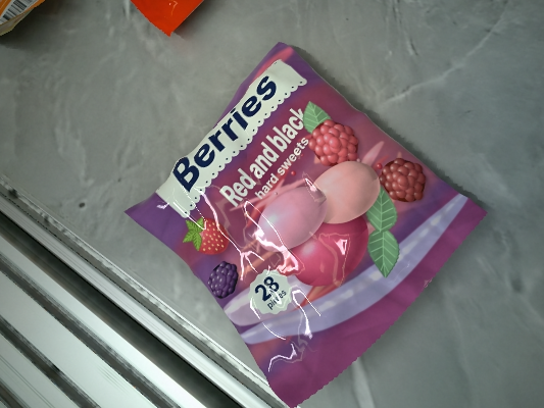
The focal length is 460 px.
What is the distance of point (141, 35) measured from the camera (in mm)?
320

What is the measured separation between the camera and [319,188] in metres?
0.231

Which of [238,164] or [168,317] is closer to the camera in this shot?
[238,164]

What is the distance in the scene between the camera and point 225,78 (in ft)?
0.974

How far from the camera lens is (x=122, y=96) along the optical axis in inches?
12.31

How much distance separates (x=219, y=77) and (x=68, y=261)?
0.162 metres

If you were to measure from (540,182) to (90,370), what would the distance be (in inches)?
10.95

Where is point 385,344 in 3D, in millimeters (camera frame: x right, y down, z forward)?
(59, 74, 240)

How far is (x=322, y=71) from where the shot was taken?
282 mm

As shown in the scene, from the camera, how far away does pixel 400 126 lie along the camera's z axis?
0.861ft

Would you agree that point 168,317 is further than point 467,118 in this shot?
Yes

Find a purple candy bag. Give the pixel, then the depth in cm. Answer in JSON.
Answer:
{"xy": [284, 219], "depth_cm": 23.2}

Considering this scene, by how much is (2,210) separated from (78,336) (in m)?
0.119

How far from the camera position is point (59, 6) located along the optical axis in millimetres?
344

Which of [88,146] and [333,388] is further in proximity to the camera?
[88,146]

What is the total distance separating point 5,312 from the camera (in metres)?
0.302

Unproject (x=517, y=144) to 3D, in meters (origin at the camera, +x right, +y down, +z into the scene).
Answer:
(0.133, -0.032, 0.245)

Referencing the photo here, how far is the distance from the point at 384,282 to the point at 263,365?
0.235ft
